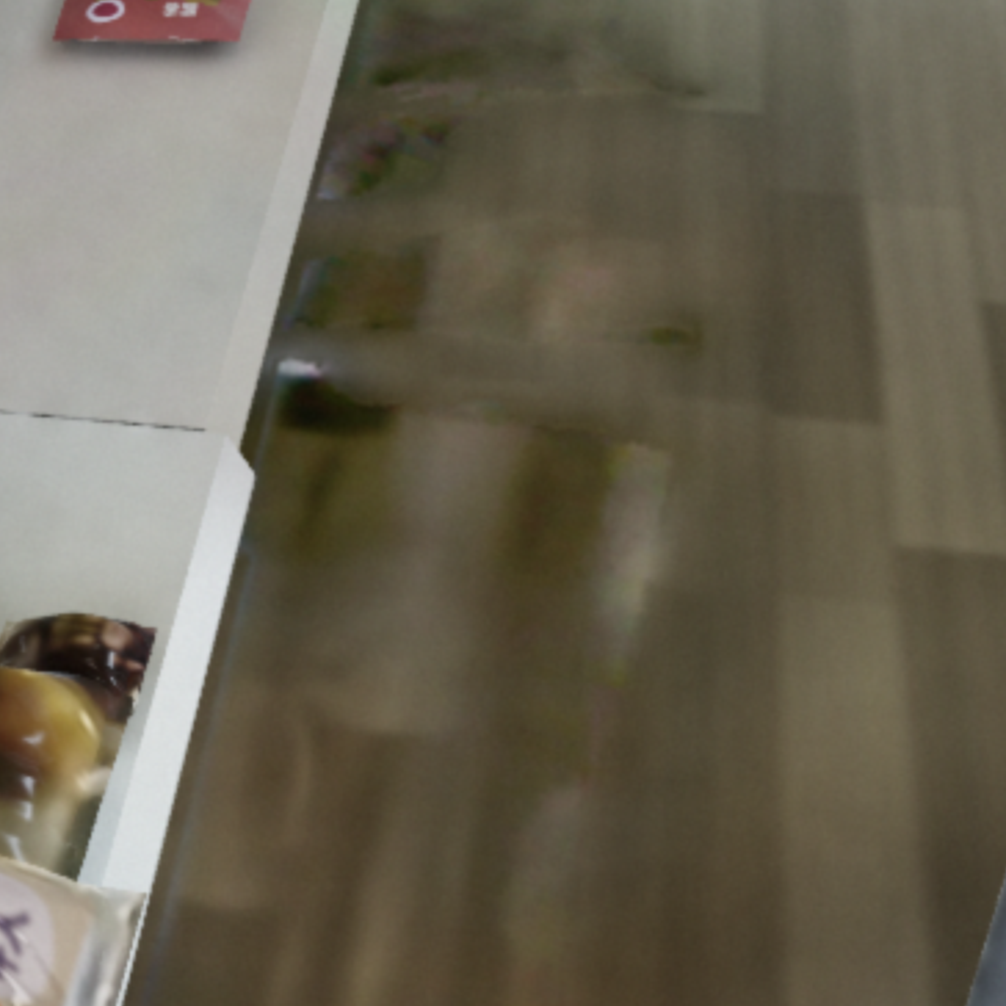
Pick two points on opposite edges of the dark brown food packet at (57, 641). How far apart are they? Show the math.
Physical size ≈ 7.4 cm
Endpoints: (2, 628), (146, 664)
Size in the image = √((146 - 2)² + (664 - 628)²) = 148 px
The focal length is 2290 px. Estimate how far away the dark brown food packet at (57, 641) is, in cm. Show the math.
Distance from the camera = focal length × physical size / size in the image = 2290 × 7.4 / 148 = 114.5 cm
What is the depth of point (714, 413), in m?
1.472
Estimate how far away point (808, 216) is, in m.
1.652
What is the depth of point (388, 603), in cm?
133.5
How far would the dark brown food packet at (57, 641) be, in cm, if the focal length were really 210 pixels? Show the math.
Distance from the camera = focal length × physical size / size in the image = 210 × 7.4 / 148 = 10.5 cm
